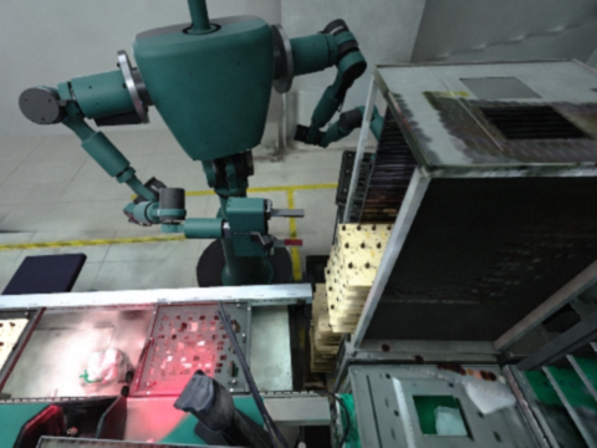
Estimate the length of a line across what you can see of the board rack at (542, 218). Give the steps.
Actual size ≈ 61.2 cm
Edges: (504, 61), (504, 348)
Size in pixels = 348 - 61 = 287 px
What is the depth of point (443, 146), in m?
0.377
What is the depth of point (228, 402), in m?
0.507
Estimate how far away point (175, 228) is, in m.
0.651
